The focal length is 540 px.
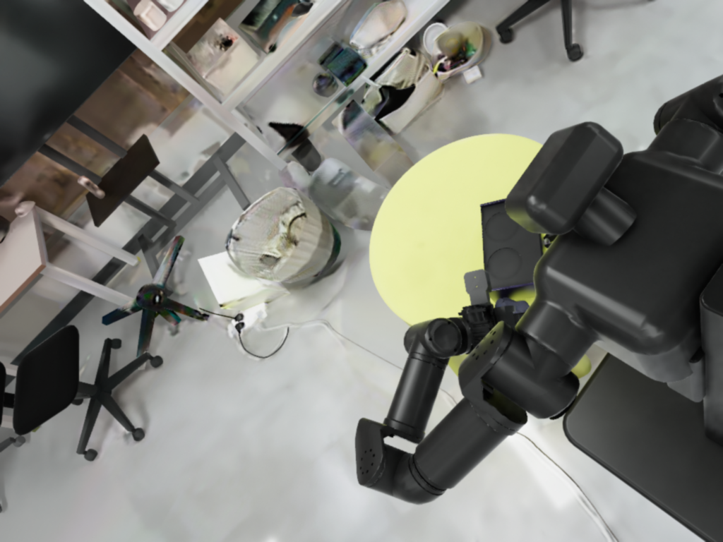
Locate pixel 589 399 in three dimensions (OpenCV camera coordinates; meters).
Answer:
(0.644, 0.364, 1.534)

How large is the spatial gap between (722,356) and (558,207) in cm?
27.9

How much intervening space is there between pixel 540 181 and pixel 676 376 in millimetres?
342

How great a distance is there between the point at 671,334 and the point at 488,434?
0.282m

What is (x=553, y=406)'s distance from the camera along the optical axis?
754 millimetres

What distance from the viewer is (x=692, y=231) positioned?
672 mm

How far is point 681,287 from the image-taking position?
0.658 metres

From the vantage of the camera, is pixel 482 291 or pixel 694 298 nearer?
pixel 694 298

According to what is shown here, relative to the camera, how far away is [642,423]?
4.746 feet

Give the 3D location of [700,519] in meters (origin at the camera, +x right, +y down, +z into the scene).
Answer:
(0.818, 0.600, 1.309)

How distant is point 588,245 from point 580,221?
3.7 centimetres

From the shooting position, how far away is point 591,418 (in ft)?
4.965

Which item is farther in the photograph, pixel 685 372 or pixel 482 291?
pixel 482 291

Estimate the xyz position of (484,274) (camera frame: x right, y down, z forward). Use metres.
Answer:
(0.254, 0.007, 1.125)

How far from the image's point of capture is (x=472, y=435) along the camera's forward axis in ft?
2.611

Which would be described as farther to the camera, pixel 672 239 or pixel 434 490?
pixel 434 490

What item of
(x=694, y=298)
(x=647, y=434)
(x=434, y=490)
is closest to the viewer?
(x=694, y=298)

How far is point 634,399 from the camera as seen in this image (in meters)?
1.477

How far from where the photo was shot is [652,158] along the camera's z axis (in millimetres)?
747

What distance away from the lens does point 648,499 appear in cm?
138.4

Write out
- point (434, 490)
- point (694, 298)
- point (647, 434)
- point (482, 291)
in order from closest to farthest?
point (694, 298) < point (434, 490) < point (482, 291) < point (647, 434)

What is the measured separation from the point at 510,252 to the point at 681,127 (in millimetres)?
595

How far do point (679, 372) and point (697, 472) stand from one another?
0.804 metres
